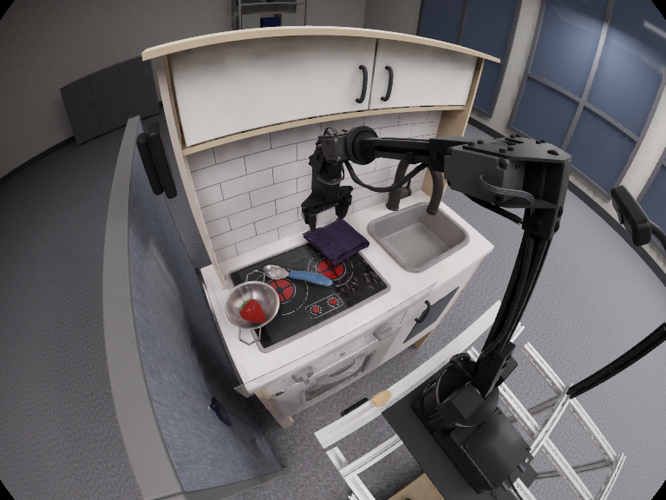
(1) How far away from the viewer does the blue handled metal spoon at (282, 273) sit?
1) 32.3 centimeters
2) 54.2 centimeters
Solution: 2
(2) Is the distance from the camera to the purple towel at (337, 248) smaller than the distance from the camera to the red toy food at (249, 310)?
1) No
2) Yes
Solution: 1
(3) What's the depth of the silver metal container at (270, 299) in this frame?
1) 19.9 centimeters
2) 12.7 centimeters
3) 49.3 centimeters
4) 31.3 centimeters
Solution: 3
